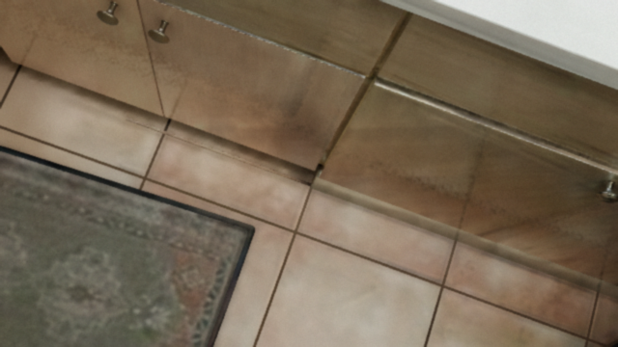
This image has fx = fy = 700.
The point at (x=210, y=286) sits deeper in the scene than the point at (x=558, y=179), by forty-four centimetres.
In this photo, of the point at (x=392, y=119) and the point at (x=292, y=315), the one closer to the camera is the point at (x=392, y=119).
The vector from the point at (x=210, y=286) to the point at (x=292, y=315) has a length of eighteen centimetres.
The distance between the lens and the point at (x=506, y=244) is one hundred forty-six centimetres.
The straight-line distance between the point at (x=32, y=230) and the point at (x=558, y=179) is one hundred four centimetres.
From the lens, the point at (x=469, y=253) is about one hundred fifty-eight centimetres away.
From the viewpoint of this photo, the point at (x=32, y=230) is one hundred forty-six centimetres away.
Between the point at (x=392, y=119) and the point at (x=506, y=244), the distance is fifty-six centimetres.
